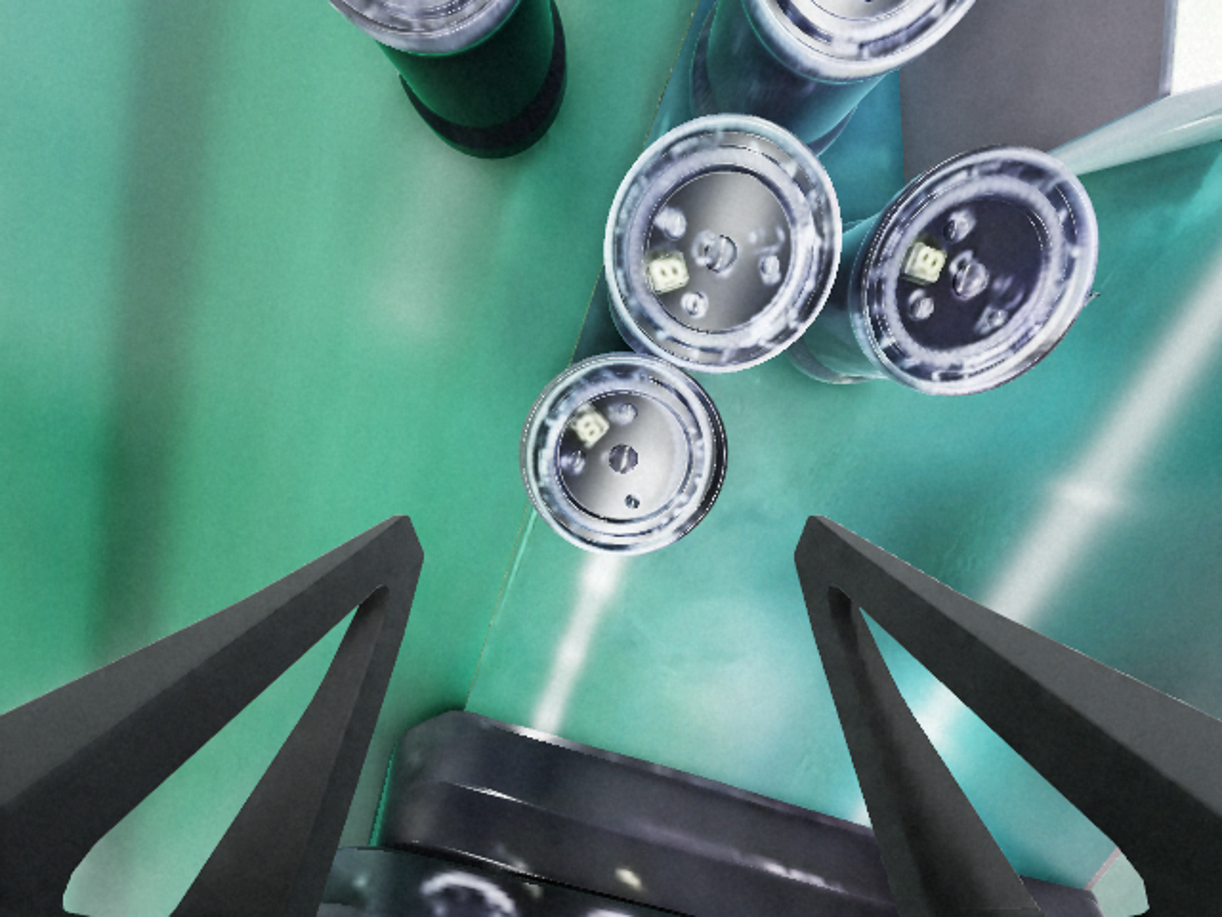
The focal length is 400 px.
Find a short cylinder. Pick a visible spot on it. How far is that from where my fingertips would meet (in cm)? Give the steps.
Where the fingertips would meet: at (608, 536), depth: about 9.2 cm
Short cylinder: at (632, 467), depth: about 13.9 cm
Forward = object depth - fingertip depth = 13.9 - 9.2 = 4.7 cm
Right of the fingertips: about 0.8 cm
Down from the fingertips: about -1.4 cm
Total distance = sqrt(forward^2 + right^2 + down^2) = sqrt(4.7^2 + 0.8^2 + (-1.4)^2) = 5.0 cm
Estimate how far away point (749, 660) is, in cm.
24.0
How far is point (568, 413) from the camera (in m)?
0.14
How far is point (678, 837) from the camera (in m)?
0.24
